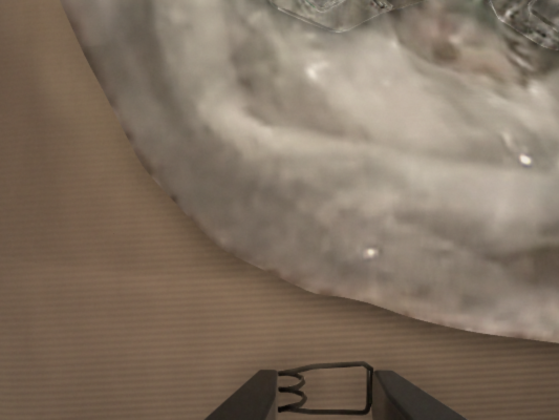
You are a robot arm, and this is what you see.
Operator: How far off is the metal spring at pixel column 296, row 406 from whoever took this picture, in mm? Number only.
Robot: 100
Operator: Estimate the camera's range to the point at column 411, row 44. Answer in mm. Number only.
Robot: 141
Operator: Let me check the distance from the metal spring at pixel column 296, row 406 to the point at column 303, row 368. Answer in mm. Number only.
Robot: 8
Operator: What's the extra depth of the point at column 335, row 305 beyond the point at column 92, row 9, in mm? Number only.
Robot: 42
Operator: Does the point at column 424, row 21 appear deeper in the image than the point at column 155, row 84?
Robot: Yes
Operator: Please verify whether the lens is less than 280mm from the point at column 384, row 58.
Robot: Yes
